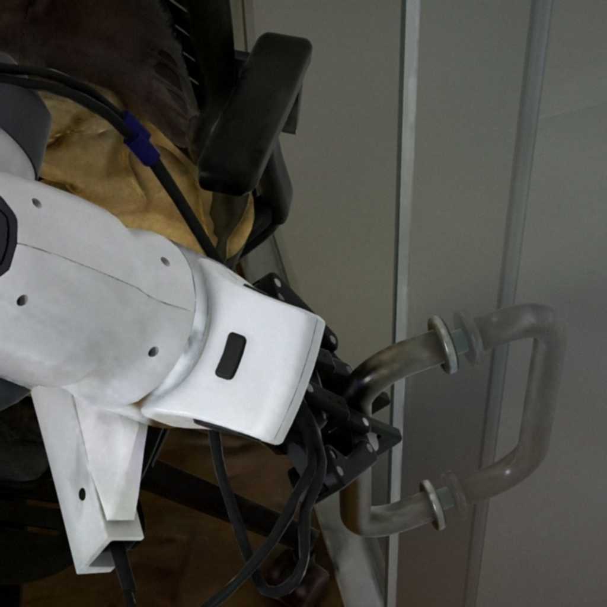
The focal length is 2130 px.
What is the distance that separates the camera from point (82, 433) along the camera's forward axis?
1061 millimetres

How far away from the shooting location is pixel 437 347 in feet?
3.70

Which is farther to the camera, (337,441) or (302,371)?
(337,441)

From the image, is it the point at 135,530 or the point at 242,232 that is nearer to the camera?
the point at 135,530

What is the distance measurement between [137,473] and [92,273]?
152 mm

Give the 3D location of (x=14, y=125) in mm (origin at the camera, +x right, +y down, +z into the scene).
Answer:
(-137, -85, 1013)

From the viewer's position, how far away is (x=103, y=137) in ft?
6.06

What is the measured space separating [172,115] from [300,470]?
0.80 meters

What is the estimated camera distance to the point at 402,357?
3.688 feet

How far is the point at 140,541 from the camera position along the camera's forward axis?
1055mm

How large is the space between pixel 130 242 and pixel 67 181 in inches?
35.22

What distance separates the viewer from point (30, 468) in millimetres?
1824

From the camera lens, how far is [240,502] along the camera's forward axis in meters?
2.20

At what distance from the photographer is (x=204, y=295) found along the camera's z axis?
39.14 inches

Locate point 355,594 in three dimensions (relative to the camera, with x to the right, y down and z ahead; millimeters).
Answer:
(55, 310, 2273)

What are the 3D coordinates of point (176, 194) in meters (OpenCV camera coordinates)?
(-0.065, -0.056, 1.083)

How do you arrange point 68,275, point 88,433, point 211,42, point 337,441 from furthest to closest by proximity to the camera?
point 211,42, point 337,441, point 88,433, point 68,275

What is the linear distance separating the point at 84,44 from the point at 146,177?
14.1 centimetres

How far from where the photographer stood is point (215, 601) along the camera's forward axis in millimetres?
984

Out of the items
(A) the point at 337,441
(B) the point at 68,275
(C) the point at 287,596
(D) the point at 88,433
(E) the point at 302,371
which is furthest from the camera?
(C) the point at 287,596

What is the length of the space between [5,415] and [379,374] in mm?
806

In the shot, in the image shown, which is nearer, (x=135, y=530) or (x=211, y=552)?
(x=135, y=530)

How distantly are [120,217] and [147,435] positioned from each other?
19.2cm
